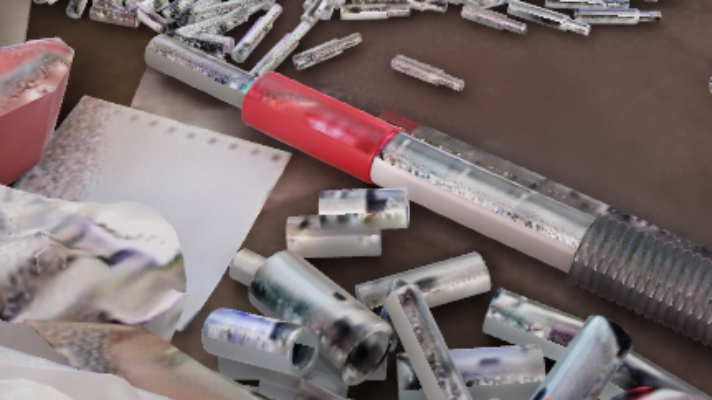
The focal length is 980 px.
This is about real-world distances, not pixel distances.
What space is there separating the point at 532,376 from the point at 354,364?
7.7 cm

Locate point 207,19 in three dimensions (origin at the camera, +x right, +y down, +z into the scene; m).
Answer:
(-0.089, -0.109, 0.591)

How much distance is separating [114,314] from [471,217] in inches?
6.89

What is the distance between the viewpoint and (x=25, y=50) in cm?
52.8

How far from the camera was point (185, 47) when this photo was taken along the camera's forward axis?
557mm

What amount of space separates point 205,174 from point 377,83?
112 millimetres

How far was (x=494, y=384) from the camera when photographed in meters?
0.423

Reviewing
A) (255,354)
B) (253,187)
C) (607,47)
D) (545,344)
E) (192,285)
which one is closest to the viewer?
(255,354)

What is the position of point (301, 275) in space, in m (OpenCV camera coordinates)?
(-0.024, 0.033, 0.435)

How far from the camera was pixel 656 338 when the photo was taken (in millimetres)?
453

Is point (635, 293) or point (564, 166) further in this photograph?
point (564, 166)

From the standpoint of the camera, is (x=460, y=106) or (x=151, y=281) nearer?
(x=151, y=281)

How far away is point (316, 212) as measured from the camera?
1.671ft

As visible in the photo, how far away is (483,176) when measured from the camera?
0.483 metres

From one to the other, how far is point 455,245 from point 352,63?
14.0 cm

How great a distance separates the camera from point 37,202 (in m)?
0.442

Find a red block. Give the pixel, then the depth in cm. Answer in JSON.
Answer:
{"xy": [10, 138], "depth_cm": 50.4}

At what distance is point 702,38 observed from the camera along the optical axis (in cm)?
56.5
